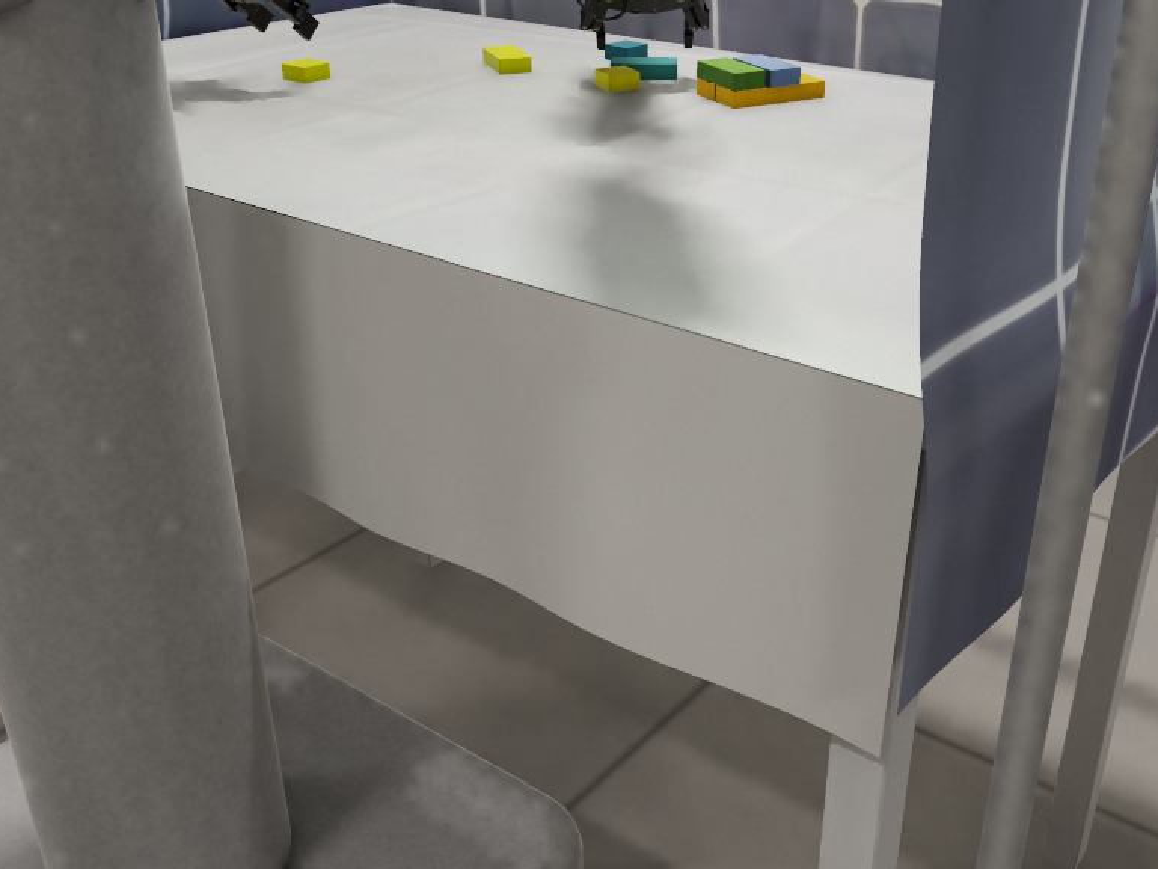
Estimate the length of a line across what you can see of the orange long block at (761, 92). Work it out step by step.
Real span ≈ 9.4 cm
Edges: (716, 98), (824, 84)
Span in the image = sqrt((824 - 716)^2 + (98 - 84)^2) = 109 px
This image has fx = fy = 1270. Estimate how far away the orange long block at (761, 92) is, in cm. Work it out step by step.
Distance from the camera = focal length * real span / span in the image = 1270 * 9.4 / 109 = 109.5 cm
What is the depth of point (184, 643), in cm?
80.3
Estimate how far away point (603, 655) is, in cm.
160.0
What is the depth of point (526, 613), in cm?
167.9
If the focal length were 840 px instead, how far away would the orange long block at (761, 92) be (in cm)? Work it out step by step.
Distance from the camera = focal length * real span / span in the image = 840 * 9.4 / 109 = 72.4 cm
